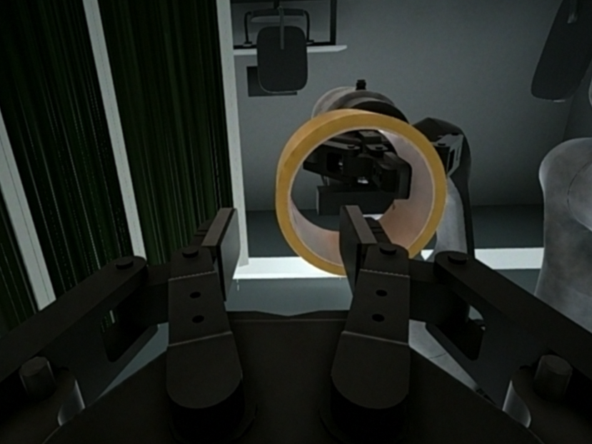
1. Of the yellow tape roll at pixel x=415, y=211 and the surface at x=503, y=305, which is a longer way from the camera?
The yellow tape roll at pixel x=415, y=211
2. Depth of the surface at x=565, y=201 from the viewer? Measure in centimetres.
50 centimetres
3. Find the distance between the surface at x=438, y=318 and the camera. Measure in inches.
4 inches
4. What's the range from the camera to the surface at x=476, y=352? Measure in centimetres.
10 centimetres
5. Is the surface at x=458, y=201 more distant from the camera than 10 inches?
Yes
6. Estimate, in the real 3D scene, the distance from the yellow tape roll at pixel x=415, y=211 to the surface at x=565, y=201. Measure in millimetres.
410 millimetres
